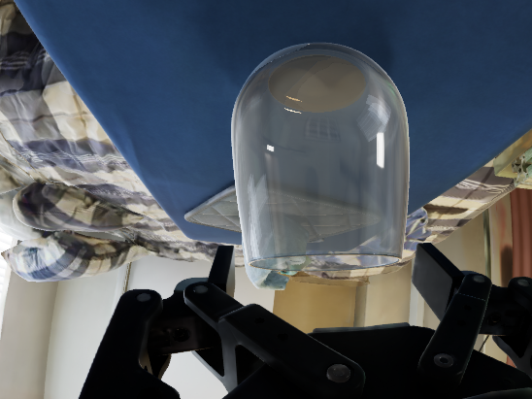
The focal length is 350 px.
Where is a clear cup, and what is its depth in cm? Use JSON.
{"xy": [313, 156], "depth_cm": 13.0}
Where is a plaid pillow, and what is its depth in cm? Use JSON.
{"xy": [54, 257], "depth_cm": 142.6}
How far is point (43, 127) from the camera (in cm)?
69.6
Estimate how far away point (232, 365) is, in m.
0.093
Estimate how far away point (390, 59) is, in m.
0.167
